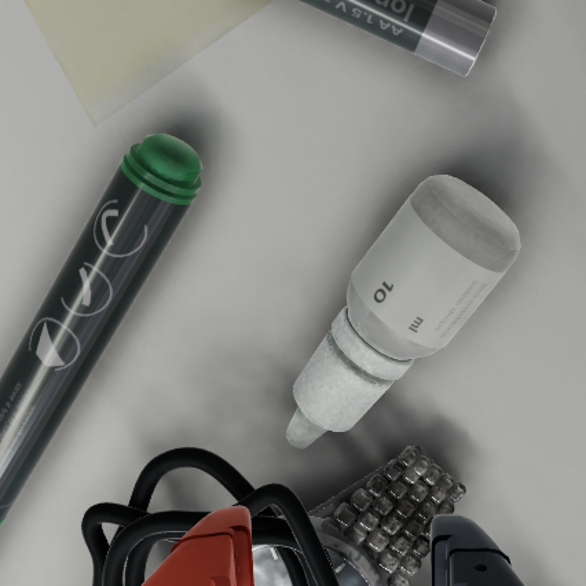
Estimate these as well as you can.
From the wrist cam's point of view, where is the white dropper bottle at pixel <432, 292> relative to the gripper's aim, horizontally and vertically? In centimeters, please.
1.7 centimetres to the right / 1.5 centimetres up
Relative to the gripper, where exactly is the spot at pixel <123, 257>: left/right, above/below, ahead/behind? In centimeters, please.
4.3 centimetres to the left / 1.7 centimetres up / 5.7 centimetres forward
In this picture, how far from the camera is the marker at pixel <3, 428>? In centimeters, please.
Approx. 20.2 centimetres
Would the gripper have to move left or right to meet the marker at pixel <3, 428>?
Left
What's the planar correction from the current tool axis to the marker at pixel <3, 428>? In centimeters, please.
7.1 centimetres to the left / 2.1 centimetres down
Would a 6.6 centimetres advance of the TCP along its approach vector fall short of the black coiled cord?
No
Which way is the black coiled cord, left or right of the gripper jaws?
Left
